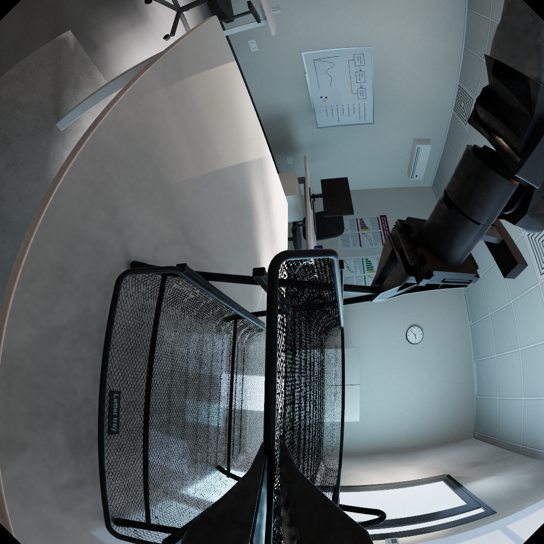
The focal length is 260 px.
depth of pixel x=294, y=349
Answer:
about 0.172 m
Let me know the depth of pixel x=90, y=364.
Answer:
about 0.183 m
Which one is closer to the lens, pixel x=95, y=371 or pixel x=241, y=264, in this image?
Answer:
pixel x=95, y=371
